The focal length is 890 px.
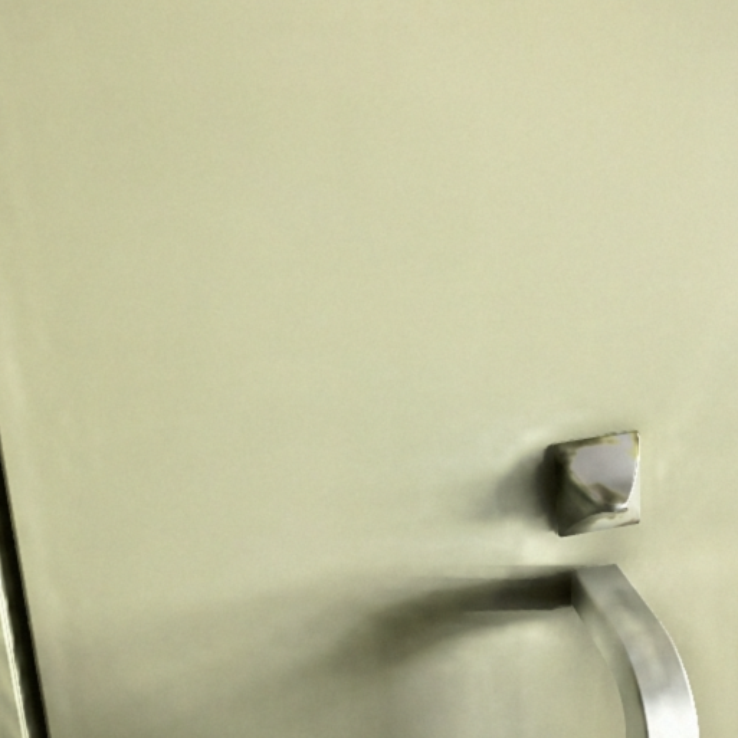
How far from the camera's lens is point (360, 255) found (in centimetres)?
13.0

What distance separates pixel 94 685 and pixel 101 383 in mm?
51

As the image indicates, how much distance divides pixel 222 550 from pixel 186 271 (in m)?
0.044

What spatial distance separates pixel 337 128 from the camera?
0.409 feet

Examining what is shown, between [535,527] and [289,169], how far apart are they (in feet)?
0.231

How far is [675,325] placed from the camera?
5.57 inches

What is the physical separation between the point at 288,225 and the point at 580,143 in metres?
0.044

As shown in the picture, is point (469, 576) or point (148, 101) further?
point (469, 576)

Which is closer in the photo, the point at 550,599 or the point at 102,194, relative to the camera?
the point at 102,194

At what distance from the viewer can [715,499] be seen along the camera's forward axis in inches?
5.99

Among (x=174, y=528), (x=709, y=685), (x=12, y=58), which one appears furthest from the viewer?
(x=709, y=685)

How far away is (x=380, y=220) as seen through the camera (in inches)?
5.09

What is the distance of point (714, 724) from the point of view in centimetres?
16.6

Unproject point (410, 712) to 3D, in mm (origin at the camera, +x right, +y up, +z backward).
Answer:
(7, -59, -155)

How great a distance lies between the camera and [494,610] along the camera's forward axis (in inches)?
5.97

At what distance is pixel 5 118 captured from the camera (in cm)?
11.8

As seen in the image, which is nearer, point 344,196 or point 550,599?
point 344,196

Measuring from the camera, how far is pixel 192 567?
0.140 m

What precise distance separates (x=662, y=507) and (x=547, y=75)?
7.4 centimetres

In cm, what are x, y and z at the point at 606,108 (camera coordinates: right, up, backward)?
(3.5, 3.8, -13.0)

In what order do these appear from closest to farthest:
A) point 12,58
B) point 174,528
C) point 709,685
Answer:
point 12,58, point 174,528, point 709,685

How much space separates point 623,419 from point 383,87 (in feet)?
0.214

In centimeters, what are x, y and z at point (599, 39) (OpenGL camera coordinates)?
(3.3, 4.7, -12.7)
